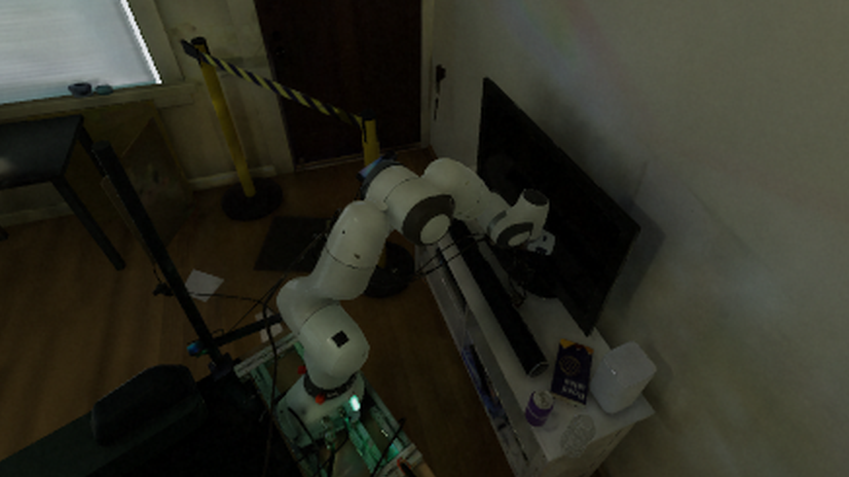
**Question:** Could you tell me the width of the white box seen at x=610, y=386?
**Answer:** 13 cm, roughly.

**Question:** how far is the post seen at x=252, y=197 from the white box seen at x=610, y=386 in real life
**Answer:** They're about 227 cm apart.

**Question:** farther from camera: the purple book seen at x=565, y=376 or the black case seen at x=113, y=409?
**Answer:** Probably the purple book.

